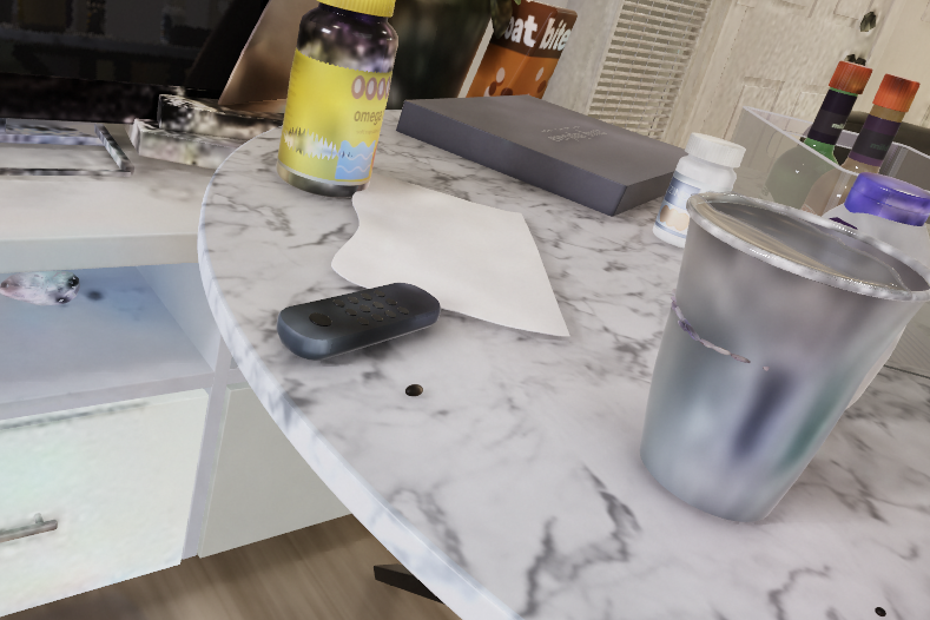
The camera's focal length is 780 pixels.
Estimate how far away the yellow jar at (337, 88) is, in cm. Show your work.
Real span ≈ 14.1 cm
Edge pixels: (317, 194), (353, 11)
Apparent span = √((353 - 317)² + (194 - 11)²) = 187 px
Depth = focal length · real span / apparent span = 780 · 14.1 / 187 = 58.8 cm
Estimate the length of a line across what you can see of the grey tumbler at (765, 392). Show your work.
Real span ≈ 14.5 cm
Edge pixels: (724, 518), (824, 218)
Apparent span = √((824 - 724)² + (518 - 218)²) = 316 px
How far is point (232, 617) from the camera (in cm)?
110.7
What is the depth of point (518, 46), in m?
1.17
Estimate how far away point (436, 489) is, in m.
0.32
